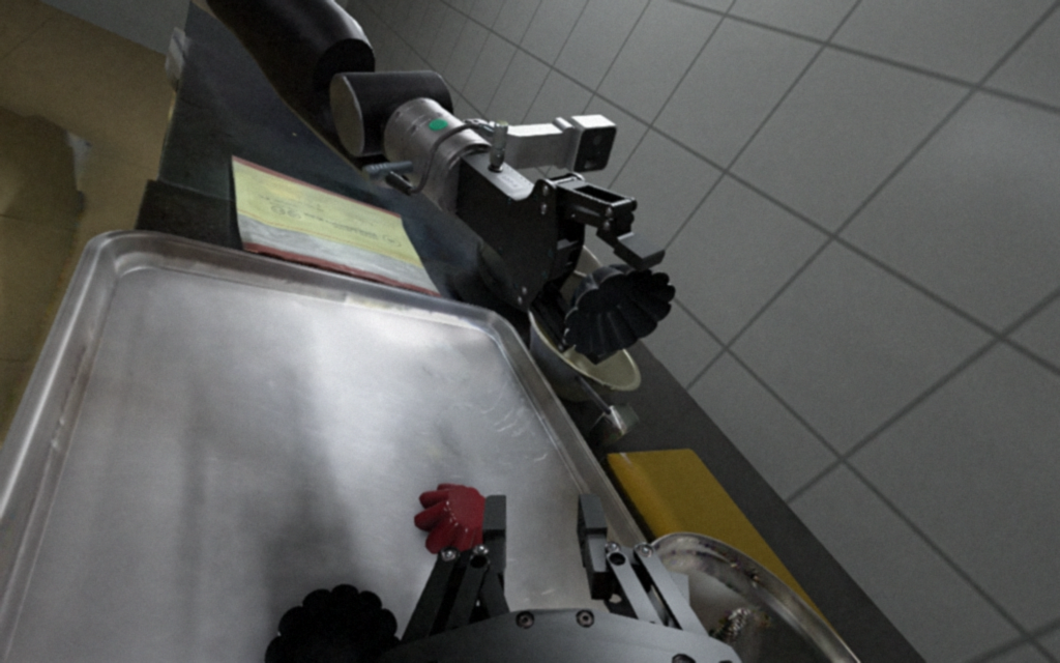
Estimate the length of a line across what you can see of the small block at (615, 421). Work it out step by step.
Real span: about 6.1 cm
Edges: (592, 439), (632, 409)
Span in pixels = sqrt((632 - 592)^2 + (439 - 409)^2) = 50 px
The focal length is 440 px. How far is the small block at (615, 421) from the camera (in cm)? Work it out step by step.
Depth = focal length * real span / span in pixels = 440 * 6.1 / 50 = 53.7 cm
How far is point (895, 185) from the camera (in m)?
0.648
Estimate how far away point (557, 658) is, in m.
0.108
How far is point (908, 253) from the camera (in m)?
0.626
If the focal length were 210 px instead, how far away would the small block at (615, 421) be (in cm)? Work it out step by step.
Depth = focal length * real span / span in pixels = 210 * 6.1 / 50 = 25.6 cm
